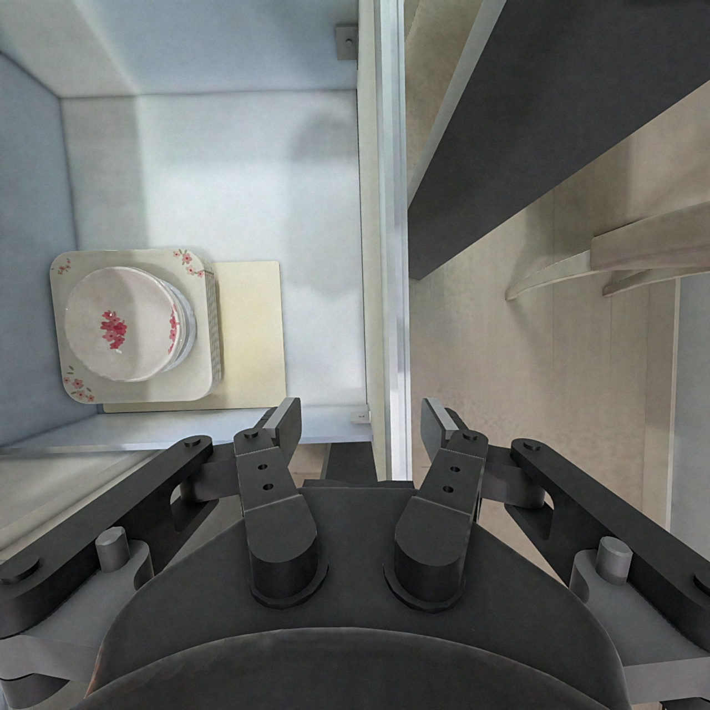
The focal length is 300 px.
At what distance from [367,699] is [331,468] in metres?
0.661

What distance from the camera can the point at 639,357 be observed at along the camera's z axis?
1.030 metres

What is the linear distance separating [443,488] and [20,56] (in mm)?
753

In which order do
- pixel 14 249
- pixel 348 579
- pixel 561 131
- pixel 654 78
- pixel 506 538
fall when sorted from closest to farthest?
pixel 348 579 < pixel 654 78 < pixel 561 131 < pixel 14 249 < pixel 506 538

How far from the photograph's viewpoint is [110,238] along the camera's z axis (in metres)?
0.512

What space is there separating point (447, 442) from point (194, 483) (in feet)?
0.293

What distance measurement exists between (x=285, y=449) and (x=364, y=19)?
0.395m

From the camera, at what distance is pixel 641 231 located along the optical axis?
0.515 metres

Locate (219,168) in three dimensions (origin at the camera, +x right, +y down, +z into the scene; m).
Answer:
(-0.231, -0.317, 0.503)

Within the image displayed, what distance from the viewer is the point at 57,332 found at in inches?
18.28

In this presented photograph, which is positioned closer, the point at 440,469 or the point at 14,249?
the point at 440,469

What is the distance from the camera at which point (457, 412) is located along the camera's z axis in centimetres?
104.2

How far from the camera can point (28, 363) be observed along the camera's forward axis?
429mm

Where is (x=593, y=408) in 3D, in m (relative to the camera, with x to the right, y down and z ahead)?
(0.846, 0.190, 1.045)

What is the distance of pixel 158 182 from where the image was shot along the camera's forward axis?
50.5 cm

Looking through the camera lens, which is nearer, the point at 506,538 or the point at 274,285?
the point at 274,285

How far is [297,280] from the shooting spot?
522 mm

